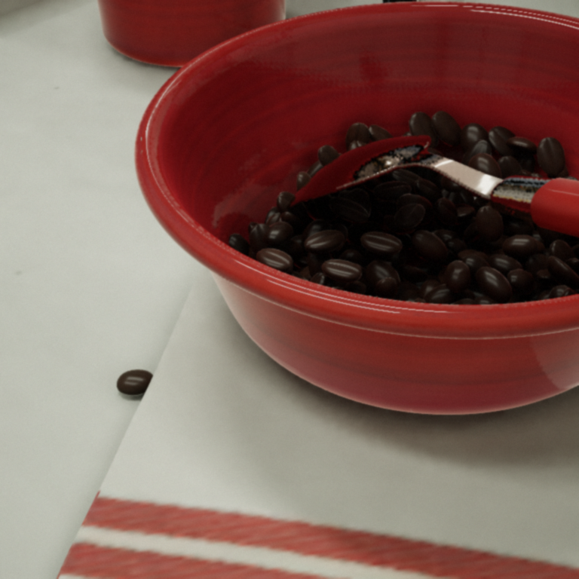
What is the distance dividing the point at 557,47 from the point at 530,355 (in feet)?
0.430

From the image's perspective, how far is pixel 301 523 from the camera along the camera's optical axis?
0.264 m

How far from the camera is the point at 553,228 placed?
267mm

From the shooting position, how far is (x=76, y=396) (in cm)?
30.8

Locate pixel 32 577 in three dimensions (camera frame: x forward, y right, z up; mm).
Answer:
(260, -60, -67)

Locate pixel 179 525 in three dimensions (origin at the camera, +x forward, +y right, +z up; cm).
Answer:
(26.5, -2.6, -5.6)

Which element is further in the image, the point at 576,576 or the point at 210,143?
the point at 210,143

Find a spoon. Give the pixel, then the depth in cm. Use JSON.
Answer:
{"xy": [346, 171], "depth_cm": 31.4}

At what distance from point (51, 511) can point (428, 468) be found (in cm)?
9.3

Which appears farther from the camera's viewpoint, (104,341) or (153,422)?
(104,341)

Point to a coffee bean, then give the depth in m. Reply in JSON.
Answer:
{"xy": [385, 191], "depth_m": 0.338}

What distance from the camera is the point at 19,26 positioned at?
19.66 inches

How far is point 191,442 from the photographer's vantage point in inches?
11.30

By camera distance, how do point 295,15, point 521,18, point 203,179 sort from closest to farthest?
point 203,179
point 521,18
point 295,15

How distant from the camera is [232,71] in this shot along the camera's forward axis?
13.29 inches

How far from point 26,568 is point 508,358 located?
0.400ft

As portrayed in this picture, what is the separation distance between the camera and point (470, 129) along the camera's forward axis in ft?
1.191

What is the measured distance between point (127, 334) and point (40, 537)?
0.076 m

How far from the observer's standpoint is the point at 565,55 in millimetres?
347
